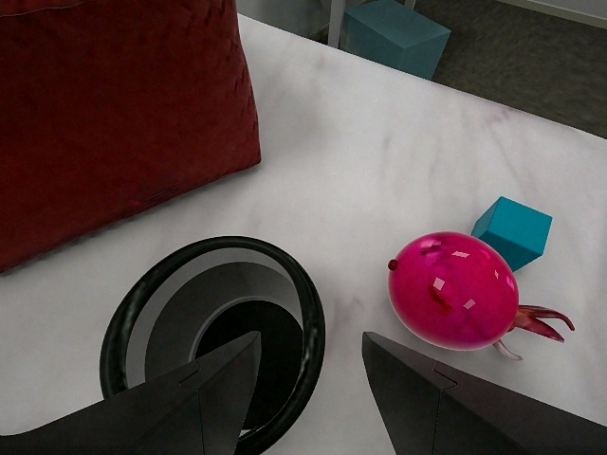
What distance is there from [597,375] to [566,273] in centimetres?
8.0

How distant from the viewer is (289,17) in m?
1.577

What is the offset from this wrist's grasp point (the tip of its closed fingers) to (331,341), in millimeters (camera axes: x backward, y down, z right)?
(-95, 41, 18)

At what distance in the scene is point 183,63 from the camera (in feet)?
0.563

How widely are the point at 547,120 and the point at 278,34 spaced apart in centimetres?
40.9

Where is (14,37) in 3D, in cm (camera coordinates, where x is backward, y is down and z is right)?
(-12.7, -8.9, -13.5)

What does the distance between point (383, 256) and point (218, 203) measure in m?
0.166

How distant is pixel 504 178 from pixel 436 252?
19.6 centimetres

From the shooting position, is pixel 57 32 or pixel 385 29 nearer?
pixel 57 32

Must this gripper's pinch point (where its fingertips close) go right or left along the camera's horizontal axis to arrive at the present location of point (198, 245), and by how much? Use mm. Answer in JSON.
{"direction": "left", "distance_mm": 55}

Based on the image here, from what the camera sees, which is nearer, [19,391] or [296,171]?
[19,391]

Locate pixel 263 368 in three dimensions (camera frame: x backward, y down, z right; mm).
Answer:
(-193, 100, -29)

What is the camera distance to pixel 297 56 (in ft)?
1.362

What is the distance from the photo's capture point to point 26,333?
0.678 feet

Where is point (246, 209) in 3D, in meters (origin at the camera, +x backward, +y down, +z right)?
(-0.267, -0.017, -0.056)

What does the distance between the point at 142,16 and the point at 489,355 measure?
0.309m

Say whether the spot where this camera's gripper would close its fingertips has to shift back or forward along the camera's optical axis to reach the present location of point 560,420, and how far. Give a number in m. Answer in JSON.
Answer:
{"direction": "back", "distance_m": 0.065}

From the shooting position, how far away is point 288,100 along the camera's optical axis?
35.9cm

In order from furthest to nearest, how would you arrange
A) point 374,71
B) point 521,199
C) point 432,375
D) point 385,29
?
point 385,29 > point 374,71 > point 521,199 > point 432,375

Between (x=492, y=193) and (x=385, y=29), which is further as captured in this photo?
(x=385, y=29)

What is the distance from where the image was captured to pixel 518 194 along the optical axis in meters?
0.281

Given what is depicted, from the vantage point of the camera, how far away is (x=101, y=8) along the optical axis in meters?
0.133

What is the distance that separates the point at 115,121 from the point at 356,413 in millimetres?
252

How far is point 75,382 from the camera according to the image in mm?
190

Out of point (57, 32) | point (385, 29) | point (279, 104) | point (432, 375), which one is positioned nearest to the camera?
point (432, 375)

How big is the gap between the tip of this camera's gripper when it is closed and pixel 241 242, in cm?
5.7

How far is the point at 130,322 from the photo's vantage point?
0.116 m
